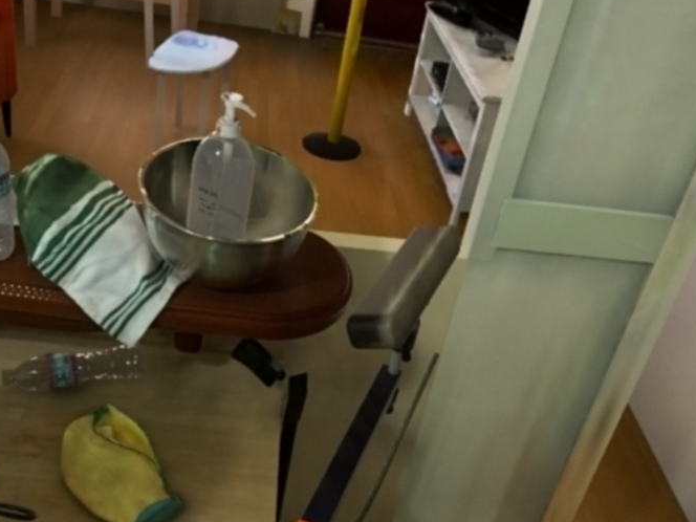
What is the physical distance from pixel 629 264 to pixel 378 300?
3.213 feet

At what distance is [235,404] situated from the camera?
4.059 ft

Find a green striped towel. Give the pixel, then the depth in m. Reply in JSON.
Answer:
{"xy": [125, 272], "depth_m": 1.150}

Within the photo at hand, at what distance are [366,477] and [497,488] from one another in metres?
0.29

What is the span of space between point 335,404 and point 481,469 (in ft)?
1.23

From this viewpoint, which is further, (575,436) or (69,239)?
(575,436)

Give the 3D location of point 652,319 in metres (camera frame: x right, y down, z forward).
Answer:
(0.571, 0.109, 1.578)

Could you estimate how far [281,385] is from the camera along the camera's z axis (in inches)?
50.69

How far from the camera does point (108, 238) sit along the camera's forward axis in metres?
1.16

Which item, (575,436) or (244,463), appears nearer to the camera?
(244,463)

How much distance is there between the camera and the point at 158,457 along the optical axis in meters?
1.13

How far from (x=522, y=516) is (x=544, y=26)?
3.697 feet

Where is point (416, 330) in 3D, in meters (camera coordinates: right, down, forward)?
(0.059, 0.060, 0.727)

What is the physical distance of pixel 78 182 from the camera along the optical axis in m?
1.19

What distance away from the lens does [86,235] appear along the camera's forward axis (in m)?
1.15

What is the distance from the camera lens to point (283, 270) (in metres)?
1.27

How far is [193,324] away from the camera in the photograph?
3.809 feet

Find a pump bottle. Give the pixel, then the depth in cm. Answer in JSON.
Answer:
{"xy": [216, 176], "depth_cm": 112.5}

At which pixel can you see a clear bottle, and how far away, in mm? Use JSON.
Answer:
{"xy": [27, 377], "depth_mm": 1163}
